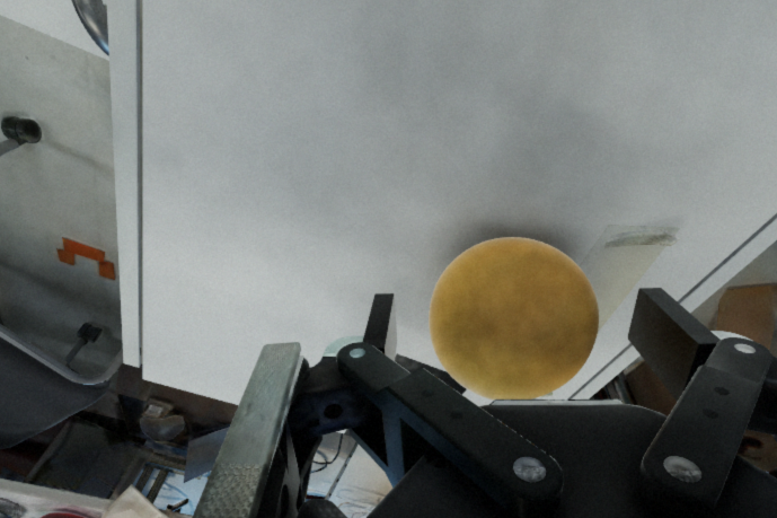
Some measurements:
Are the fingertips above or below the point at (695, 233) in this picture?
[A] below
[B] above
A

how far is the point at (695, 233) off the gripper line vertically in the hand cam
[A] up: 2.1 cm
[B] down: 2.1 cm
A

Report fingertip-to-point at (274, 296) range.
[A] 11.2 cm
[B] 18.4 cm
A

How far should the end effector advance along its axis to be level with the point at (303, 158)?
1.5 cm

